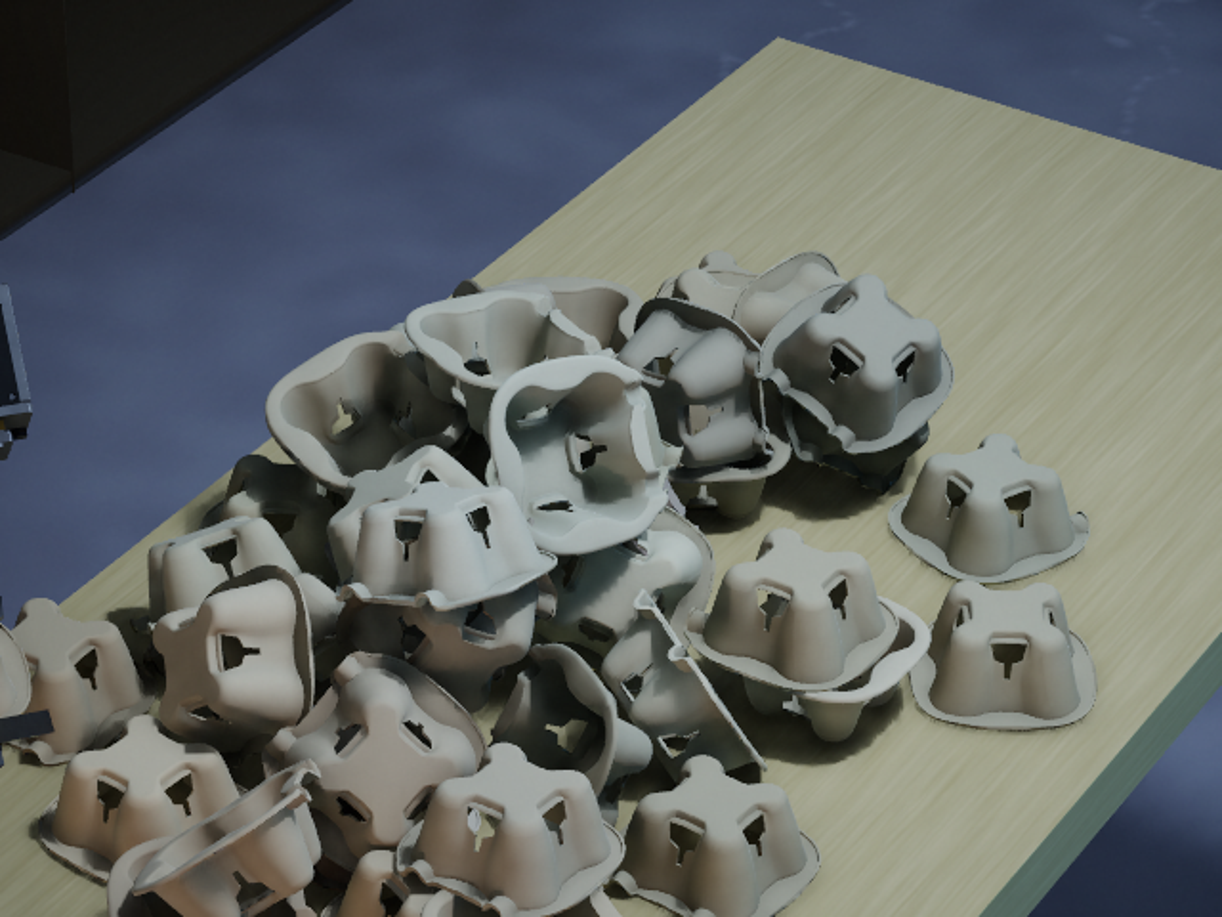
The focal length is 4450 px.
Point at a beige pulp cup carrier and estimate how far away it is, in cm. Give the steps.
Position in the image: (270, 690)
Edges: (158, 715), (311, 628)
Size in the image = √((311 − 158)² + (715 − 628)²) = 176 px
Actual size ≈ 9.9 cm
Depth = focal length × actual size ÷ size in the image = 4450 × 9.9 ÷ 176 = 250.3 cm
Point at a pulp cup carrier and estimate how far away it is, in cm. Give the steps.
Position in the image: (791, 354)
Edges: (793, 305), (927, 421)
Size in the image = √((927 − 793)² + (421 − 305)²) = 177 px
Actual size ≈ 11.0 cm
Depth = focal length × actual size ÷ size in the image = 4450 × 11.0 ÷ 177 = 276.6 cm
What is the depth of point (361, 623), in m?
2.437
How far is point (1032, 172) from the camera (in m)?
3.085
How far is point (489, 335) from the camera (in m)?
2.646
